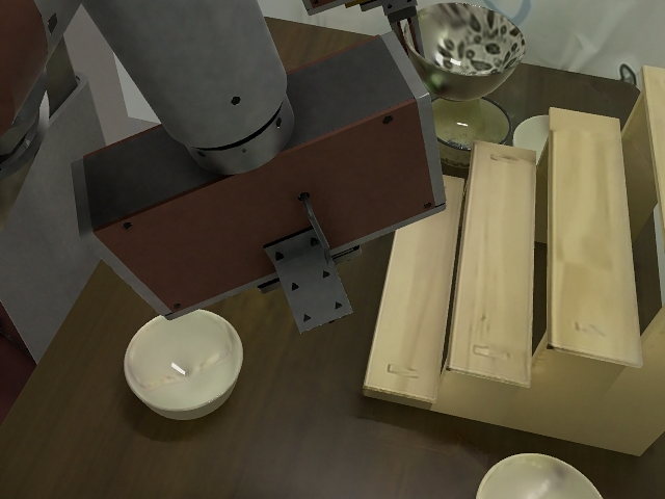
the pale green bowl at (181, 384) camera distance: 65.1 centimetres
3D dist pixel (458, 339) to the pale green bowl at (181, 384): 27.0 centimetres
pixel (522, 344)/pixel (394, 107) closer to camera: pixel (394, 107)
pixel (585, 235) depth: 57.6 centimetres
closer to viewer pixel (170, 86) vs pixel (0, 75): pixel (0, 75)
